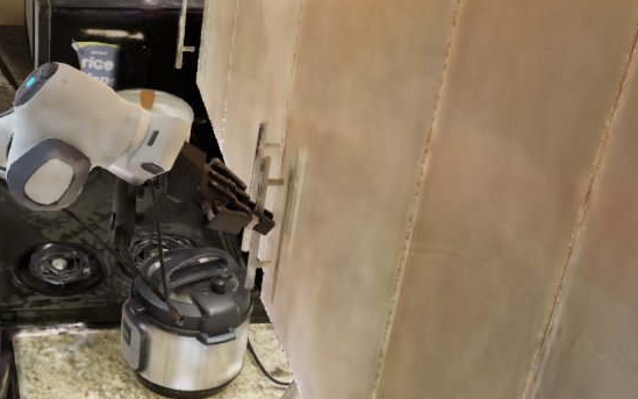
[request] Nearer to camera: the cabinet door @ (356, 22), or the spot at (78, 389)? Tell me briefly.
[reply] Going with the cabinet door @ (356, 22).
[request] Which is nearer in depth, the spot at (286, 292) or the spot at (133, 292)? Answer in a sentence.
[reply] It's the spot at (286, 292).
[request] From the camera, how far is the spot at (177, 380)? Tell me briefly.
[reply] Maybe 225 centimeters.
[request] Which object, the spot at (430, 139) or the spot at (221, 350), has more distance to the camera? Answer in a sentence.
[reply] The spot at (221, 350) is further.
[request] what depth is the spot at (481, 134) at
Answer in a sentence.
[reply] It's roughly 97 centimeters from the lens.
[request] how far away is the cabinet door @ (356, 22) from the spot at (286, 292)
Tell me briefly.
[reply] Estimated: 43 centimeters.
